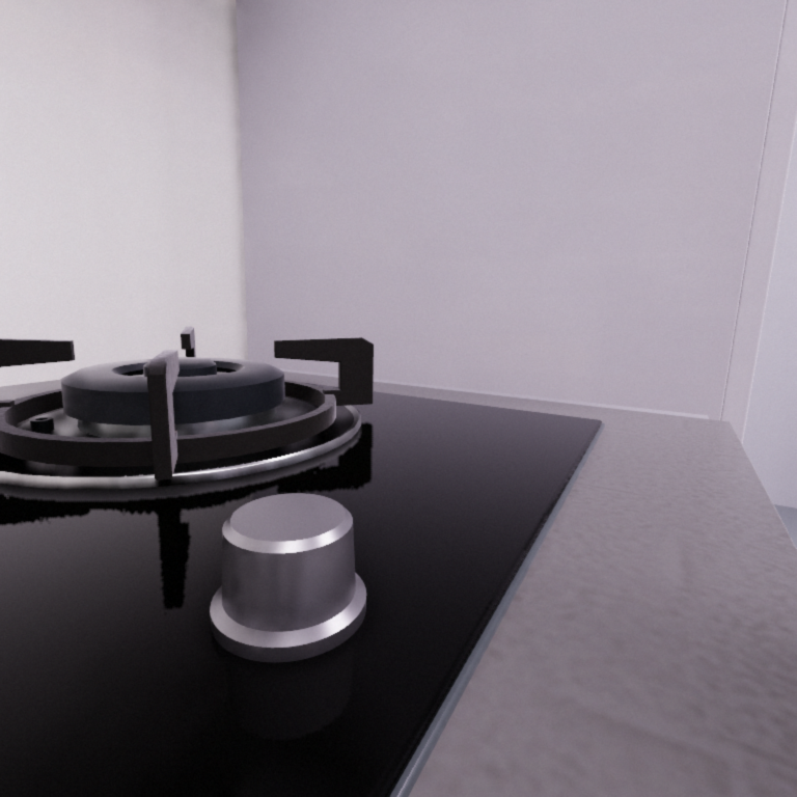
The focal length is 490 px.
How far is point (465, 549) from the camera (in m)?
0.170
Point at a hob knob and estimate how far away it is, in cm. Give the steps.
Position in the image: (309, 595)
Endpoints: (287, 493), (287, 661)
Apparent size = 661 − 493 = 168 px
Actual size ≈ 4.3 cm
Distance from the camera = focal length × actual size ÷ apparent size = 490 × 4.3 ÷ 168 = 12.5 cm
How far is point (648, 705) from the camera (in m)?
0.113
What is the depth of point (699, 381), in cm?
45.6
